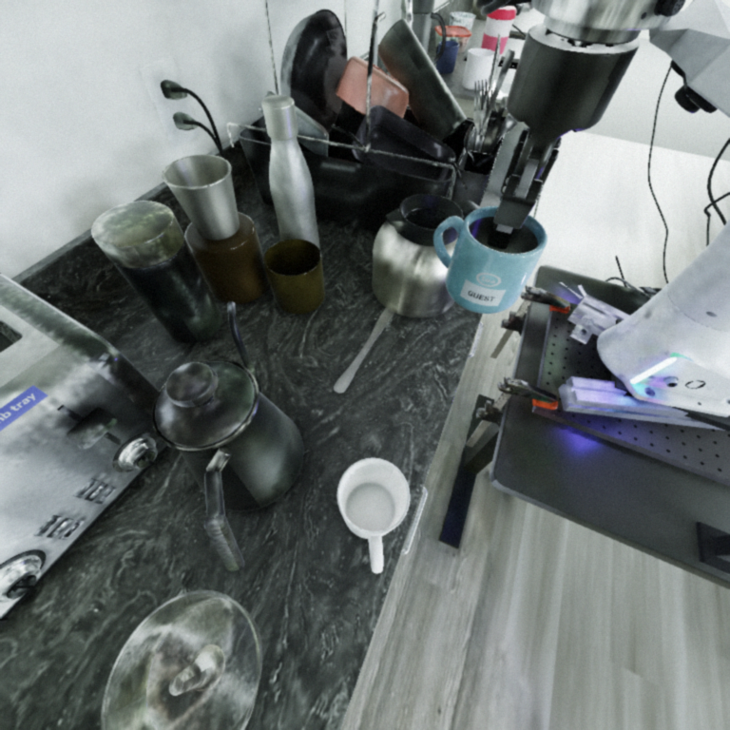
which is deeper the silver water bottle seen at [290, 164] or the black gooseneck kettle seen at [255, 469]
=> silver water bottle
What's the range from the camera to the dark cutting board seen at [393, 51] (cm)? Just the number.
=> 61.1
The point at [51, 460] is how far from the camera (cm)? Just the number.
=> 29.3
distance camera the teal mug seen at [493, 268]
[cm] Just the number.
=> 31.5
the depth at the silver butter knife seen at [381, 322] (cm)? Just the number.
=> 55.9
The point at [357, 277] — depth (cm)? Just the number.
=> 62.3
